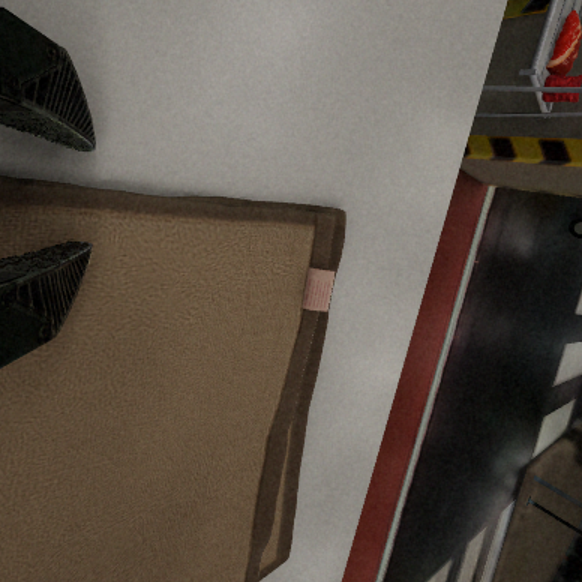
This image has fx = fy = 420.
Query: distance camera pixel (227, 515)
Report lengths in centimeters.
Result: 34.0 cm
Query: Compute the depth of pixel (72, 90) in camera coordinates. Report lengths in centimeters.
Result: 13.9 cm
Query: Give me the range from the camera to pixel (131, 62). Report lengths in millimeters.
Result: 182 mm
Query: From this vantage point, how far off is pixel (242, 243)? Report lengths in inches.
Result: 10.3 in
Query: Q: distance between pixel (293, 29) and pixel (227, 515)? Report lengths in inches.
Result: 13.7 in
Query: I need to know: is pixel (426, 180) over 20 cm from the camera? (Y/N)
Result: Y
